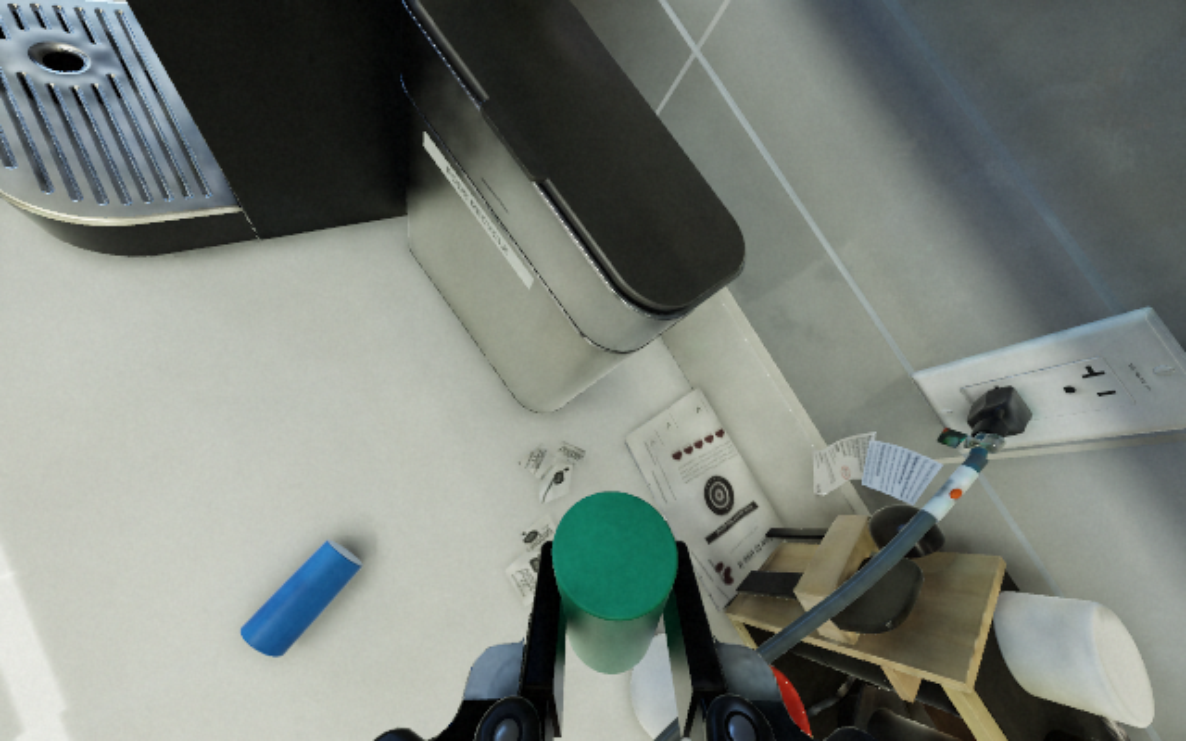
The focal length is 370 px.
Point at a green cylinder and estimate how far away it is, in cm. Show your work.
Position in the image: (603, 565)
Opposite edges: (555, 582), (674, 582)
Span in pixels = 674 - 555 = 119 px
Actual span ≈ 2.7 cm
Depth = focal length * actual span / span in pixels = 370 * 2.7 / 119 = 8.4 cm
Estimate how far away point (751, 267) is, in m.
0.367
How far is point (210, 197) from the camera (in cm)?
28.1
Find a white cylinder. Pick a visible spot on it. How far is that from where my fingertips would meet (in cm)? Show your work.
Where the fingertips would meet: pixel (609, 563), depth ≈ 11.4 cm
White cylinder: pixel (1072, 654), depth ≈ 22.0 cm
Forward = object depth - fingertip depth = 22.0 - 11.4 = 10.6 cm
Right of the fingertips ≈ 27.6 cm
Down from the fingertips ≈ 10.8 cm
Total distance = sqrt(forward^2 + right^2 + down^2) = sqrt(10.6^2 + 27.6^2 + 10.8^2) = 31.5 cm
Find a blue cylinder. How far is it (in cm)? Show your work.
Position in the image: (264, 627)
Opposite edges: (283, 582), (318, 615)
Span in pixels = sqrt((318 - 283)^2 + (615 - 582)^2) = 48 px
Actual span ≈ 3.1 cm
Depth = focal length * actual span / span in pixels = 370 * 3.1 / 48 = 23.9 cm
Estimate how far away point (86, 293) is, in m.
0.266
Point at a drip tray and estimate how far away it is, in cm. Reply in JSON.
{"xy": [108, 236], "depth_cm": 26.1}
